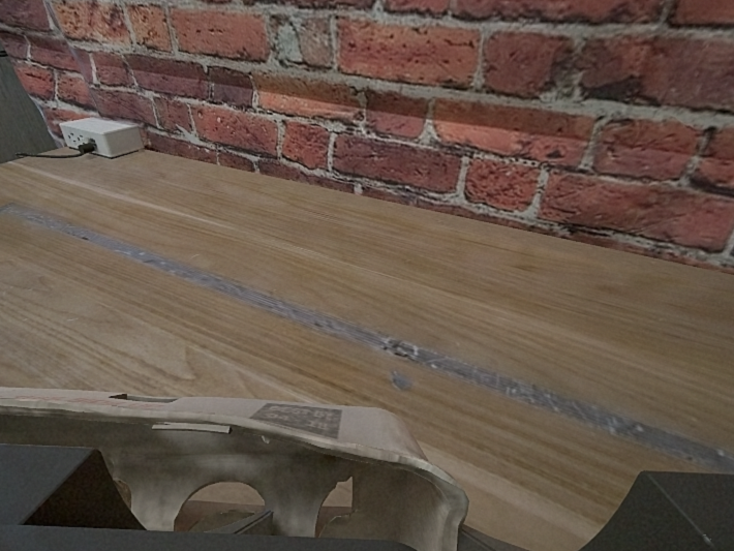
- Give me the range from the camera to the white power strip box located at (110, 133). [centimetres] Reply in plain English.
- 71.0 cm from the camera.
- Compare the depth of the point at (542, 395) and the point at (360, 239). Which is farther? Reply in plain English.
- The point at (360, 239) is farther.
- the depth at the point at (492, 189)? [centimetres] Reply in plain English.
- Approximately 51.3 cm.
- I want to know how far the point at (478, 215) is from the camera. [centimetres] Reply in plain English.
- Roughly 53.3 cm from the viewpoint.
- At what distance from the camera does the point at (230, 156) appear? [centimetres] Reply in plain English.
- 70.0 cm.
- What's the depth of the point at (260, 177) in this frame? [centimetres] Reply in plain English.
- It's 65.5 cm away.
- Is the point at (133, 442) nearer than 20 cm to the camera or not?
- yep
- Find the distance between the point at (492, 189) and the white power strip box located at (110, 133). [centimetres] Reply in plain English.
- Straight line: 66.5 cm.
